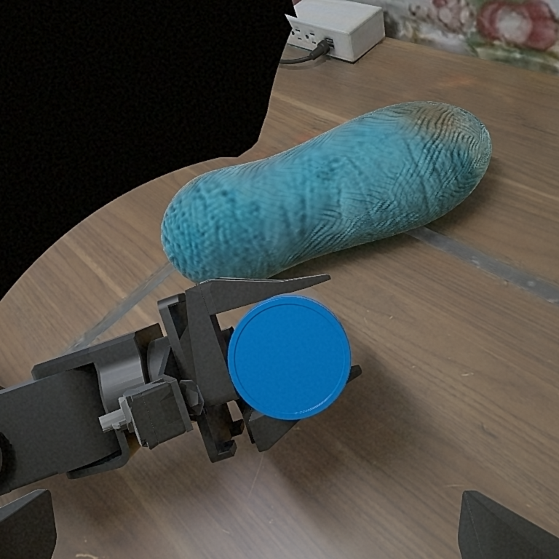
1. Find the distance between the blue yarn at (399,188) and the camera. A rough figure will do. Tell me briefly.
The depth of the blue yarn at (399,188) is 18 inches.
2. How far off is the point at (554,190) from whoever took this picture? A rough figure will do. Use a full sentence.
The distance from the camera to the point at (554,190) is 20 inches.
3. How far is the point at (316,193) from where the picture was taken? A rough figure will do. Use a full sentence.
The camera is separated from the point at (316,193) by 18 inches.
4. Range to the point at (389,538)? A rough figure will do. Use a full sentence.
The point at (389,538) lies at roughly 15 inches from the camera.
5. how far is the point at (191,299) from the blue yarn at (399,188) in real life
A rough figure will do. Use a full sentence.
The segment joining the blue yarn at (399,188) and the point at (191,299) has a length of 9 inches.
